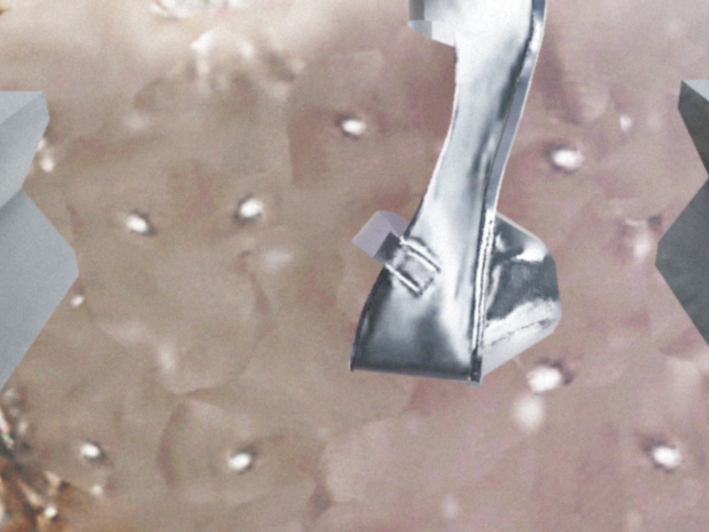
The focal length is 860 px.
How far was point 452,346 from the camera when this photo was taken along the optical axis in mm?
336

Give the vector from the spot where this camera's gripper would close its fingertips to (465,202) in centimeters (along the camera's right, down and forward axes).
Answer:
(4.1, -1.1, 22.1)

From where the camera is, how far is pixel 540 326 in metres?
0.34

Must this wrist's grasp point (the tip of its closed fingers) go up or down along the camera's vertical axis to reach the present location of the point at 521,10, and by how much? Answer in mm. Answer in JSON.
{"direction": "up", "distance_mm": 78}

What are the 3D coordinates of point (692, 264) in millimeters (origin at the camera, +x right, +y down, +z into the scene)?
(35, 0, 87)

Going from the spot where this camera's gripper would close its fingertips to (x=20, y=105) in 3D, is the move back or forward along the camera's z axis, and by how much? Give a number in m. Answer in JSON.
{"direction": "back", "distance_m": 0.017}

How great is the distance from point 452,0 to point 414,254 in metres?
0.10

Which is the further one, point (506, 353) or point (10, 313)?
point (506, 353)

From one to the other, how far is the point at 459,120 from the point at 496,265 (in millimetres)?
57

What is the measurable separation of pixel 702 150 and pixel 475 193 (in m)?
0.23

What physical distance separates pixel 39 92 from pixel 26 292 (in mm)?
21

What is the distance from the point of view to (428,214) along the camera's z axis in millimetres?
324

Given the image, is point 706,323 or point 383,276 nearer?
point 706,323

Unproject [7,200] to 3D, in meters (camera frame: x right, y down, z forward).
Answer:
(-0.036, -0.007, 0.090)

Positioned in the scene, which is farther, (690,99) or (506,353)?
(506,353)

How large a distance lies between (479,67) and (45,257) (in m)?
0.24

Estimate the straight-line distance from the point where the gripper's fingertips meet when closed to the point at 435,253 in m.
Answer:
0.23

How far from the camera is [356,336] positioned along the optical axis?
34.5 cm

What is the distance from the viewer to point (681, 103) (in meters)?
0.09

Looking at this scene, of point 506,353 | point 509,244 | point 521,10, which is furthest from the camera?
point 506,353

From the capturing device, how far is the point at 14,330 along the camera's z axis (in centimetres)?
8.1

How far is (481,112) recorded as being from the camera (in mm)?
312

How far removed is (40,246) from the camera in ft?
0.30

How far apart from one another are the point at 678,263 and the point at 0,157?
0.222 feet

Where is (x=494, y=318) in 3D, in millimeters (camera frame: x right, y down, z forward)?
(55, 21, 332)

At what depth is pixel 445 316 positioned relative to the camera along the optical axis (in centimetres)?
33.0

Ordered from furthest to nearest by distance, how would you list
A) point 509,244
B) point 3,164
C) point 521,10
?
point 509,244
point 521,10
point 3,164
